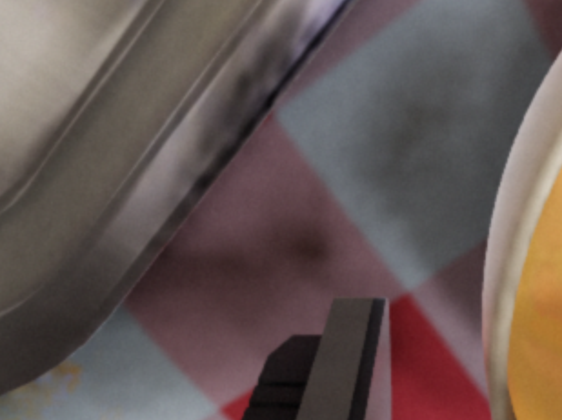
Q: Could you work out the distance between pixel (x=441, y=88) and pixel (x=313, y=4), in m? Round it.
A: 0.03 m
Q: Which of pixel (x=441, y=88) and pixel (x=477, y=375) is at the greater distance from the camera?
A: pixel (x=477, y=375)
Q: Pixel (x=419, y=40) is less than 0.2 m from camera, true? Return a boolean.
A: true
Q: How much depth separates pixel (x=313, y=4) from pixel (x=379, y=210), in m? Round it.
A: 0.03 m
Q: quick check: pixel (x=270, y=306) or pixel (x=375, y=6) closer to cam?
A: pixel (x=375, y=6)
